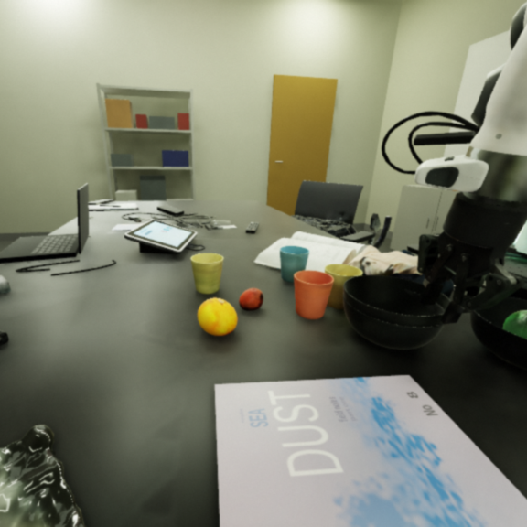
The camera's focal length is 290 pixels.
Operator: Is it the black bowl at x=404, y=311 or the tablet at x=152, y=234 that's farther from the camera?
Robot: the tablet
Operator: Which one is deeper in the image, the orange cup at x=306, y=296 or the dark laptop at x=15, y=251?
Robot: the dark laptop
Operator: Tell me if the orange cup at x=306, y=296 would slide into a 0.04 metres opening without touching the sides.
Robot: no
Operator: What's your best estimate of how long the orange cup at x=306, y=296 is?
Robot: 0.103 metres
